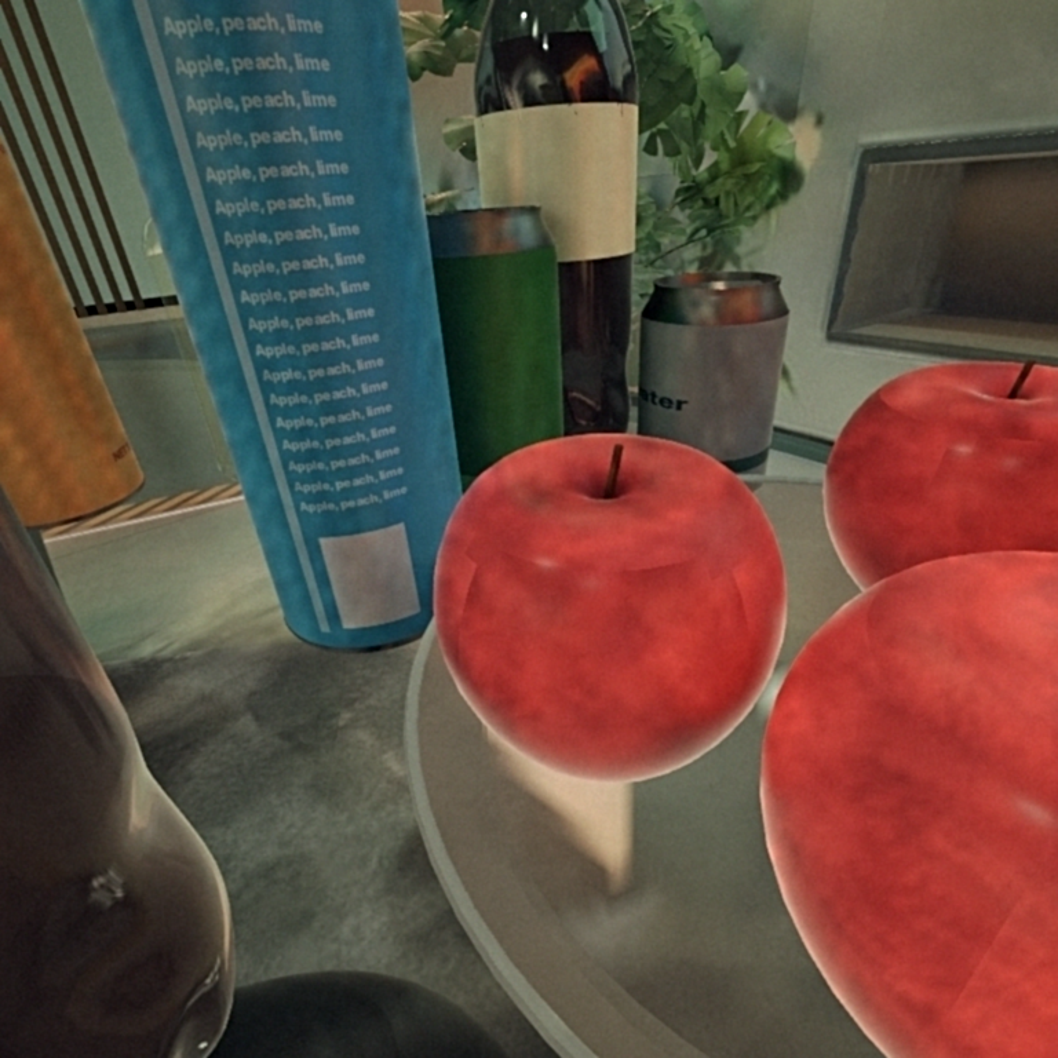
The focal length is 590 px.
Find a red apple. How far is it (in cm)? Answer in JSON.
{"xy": [650, 583], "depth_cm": 9.7}
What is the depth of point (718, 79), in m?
0.92
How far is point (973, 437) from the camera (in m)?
0.14
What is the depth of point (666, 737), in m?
0.10
